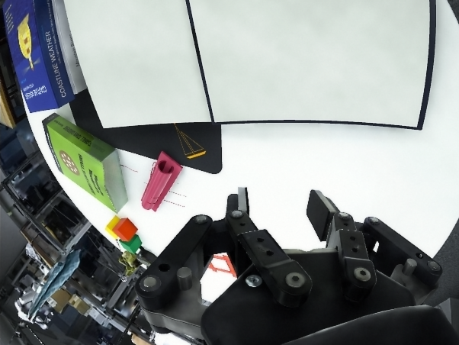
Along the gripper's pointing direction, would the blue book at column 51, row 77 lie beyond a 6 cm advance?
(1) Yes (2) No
(1) Yes
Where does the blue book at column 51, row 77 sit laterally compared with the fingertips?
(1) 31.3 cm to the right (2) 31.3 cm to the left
(2) 31.3 cm to the left
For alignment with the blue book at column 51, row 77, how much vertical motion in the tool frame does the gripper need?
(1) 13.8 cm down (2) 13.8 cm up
(2) 13.8 cm up
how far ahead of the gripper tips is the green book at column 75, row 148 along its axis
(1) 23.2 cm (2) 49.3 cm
(1) 23.2 cm
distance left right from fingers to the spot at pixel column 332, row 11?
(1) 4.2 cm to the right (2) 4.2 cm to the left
(1) 4.2 cm to the right
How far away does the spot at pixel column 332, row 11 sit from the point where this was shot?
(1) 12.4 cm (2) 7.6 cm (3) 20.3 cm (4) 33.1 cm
(1) 12.4 cm
